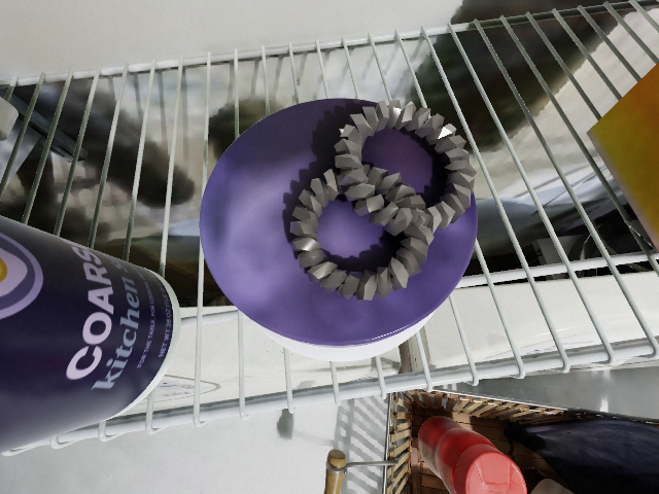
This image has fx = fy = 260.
**Depth estimate for point x=123, y=102, please.**
Approximately 0.303 metres.

**Work out how far point x=117, y=135 is from the camera's viewpoint.**
About 0.343 metres.

**Depth to point x=170, y=181, please.**
Depth: 0.192 metres.

**how about point x=274, y=469, is it farther than 0.2 metres from the camera
Answer yes or no.**
Yes.

